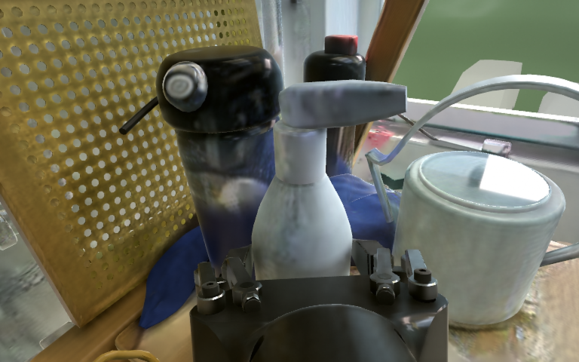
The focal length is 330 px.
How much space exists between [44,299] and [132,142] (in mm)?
343

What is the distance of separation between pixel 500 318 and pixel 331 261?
0.206 meters

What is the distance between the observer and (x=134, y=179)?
564 mm

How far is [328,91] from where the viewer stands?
0.156m

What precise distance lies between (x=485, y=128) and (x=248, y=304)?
93.4 cm

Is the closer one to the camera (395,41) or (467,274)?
(467,274)

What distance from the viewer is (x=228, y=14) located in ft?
1.371

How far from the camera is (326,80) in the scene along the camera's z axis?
425 mm

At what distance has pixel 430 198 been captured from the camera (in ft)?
0.883

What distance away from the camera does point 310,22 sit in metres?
0.874

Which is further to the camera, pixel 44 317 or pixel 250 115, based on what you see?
pixel 44 317

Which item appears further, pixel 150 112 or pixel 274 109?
pixel 150 112

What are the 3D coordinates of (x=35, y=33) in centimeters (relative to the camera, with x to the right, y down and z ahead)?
(-20.0, -11.6, 25.7)

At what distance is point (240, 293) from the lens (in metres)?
0.116

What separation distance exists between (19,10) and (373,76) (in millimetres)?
410

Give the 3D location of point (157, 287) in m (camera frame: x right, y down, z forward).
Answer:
(-0.138, 0.111, 0.338)

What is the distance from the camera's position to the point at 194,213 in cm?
40.4
